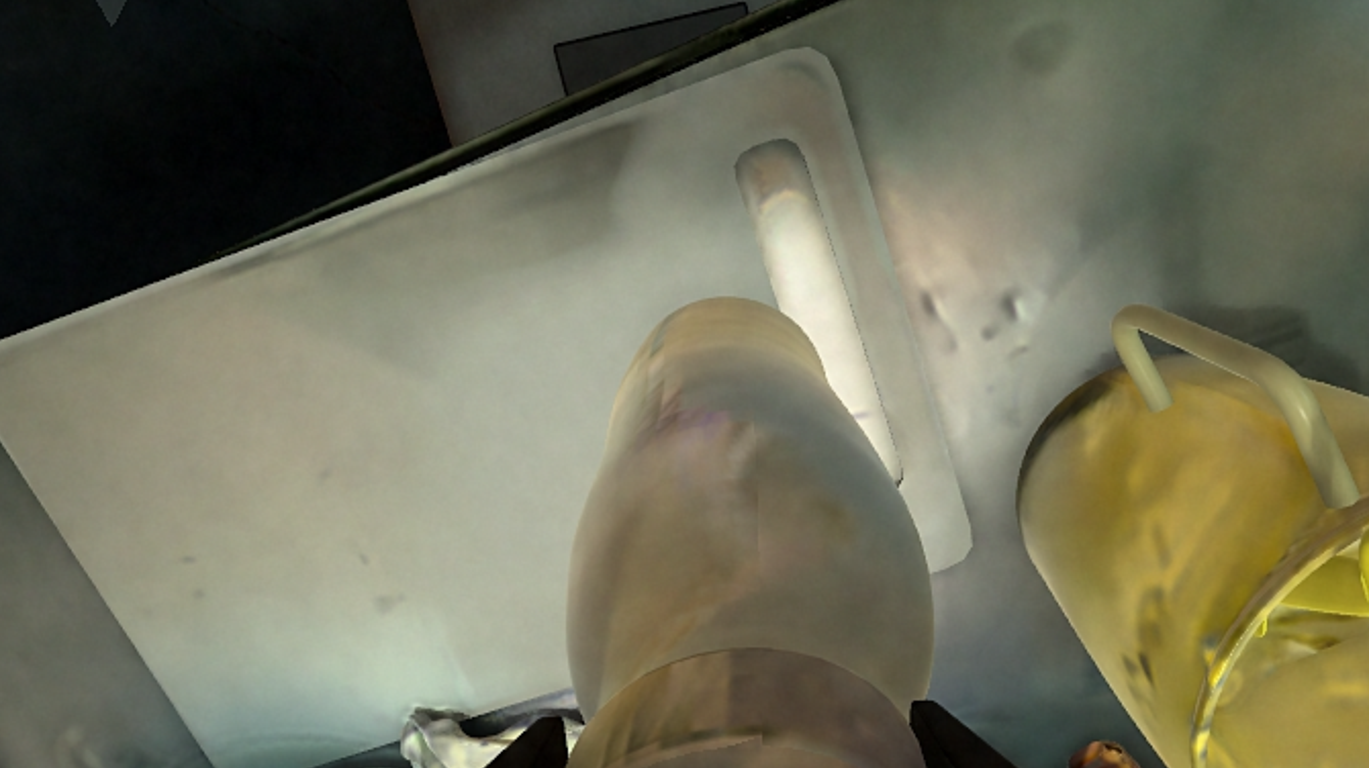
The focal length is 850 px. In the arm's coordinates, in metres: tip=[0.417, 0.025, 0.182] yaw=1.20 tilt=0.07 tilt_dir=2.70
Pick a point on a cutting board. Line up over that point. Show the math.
Cutting board: pixel (358, 493)
Spot straight below the gripper: (728, 385)
Error right in the image ≈ -0.141 m
Error up in the image ≈ -0.043 m
Image right, in the arm's axes = (cos(yaw), sin(yaw)) = (cos(1.20), sin(1.20)) = (0.362, 0.932)
Image up, in the arm's axes = (-sin(yaw), cos(yaw)) = (-0.932, 0.362)
Move = error right × image right + error up × image up = -0.141 × (0.362, 0.932) + (-0.043) × (-0.932, 0.362) = (-0.011, -0.147) m
Target = tip + move = (0.417, 0.025) + (-0.011, -0.147) = (0.406, -0.122) m
Distance to move = √((-0.011)² + (-0.147)²) = 0.147 m
Lined up to begin with (within 0.02 m)? 0.147 ≥ 0.02, so no
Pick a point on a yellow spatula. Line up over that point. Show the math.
Yellow spatula: pixel (1337, 593)
Spot straight below the gripper: (728, 385)
Error right in the image ≈ 0.133 m
Error up in the image ≈ -0.022 m
Image right, in the arm's axes = (cos(yaw), sin(yaw)) = (cos(1.20), sin(1.20)) = (0.362, 0.932)
Image up, in the arm's axes = (-sin(yaw), cos(yaw)) = (-0.932, 0.362)
Move = error right × image right + error up × image up = 0.133 × (0.362, 0.932) + (-0.022) × (-0.932, 0.362) = (0.069, 0.116) m
Target = tip + move = (0.417, 0.025) + (0.069, 0.116) = (0.486, 0.141) m
Distance to move = √(0.069² + 0.116²) = 0.135 m
Lined up to begin with (within 0.02 m)? 0.135 ≥ 0.02, so no
